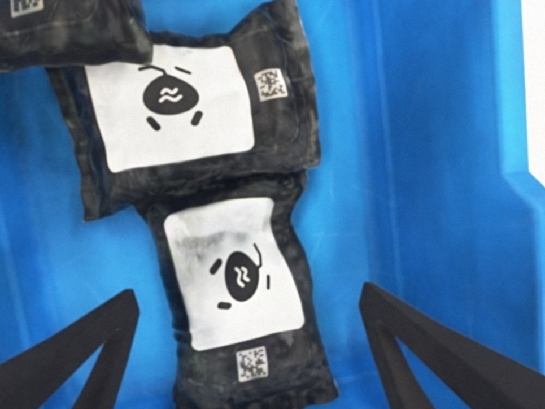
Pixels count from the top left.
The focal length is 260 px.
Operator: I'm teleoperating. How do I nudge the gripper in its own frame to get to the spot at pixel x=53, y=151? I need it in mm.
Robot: It's 102mm left, 44mm up and 61mm forward.
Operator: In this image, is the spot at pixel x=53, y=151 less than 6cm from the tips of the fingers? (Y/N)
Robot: N
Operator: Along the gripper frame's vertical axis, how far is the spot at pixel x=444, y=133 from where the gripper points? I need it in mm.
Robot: The gripper should go 59mm up.
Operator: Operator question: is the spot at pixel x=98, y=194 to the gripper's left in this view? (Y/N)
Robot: Y
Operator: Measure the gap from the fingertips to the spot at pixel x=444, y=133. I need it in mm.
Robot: About 105mm from the spot at pixel x=444, y=133.
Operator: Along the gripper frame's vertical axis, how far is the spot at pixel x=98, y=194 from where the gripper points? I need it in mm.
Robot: The gripper should go 30mm up.
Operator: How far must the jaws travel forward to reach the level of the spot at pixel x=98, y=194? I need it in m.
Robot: About 0.038m along the axis.
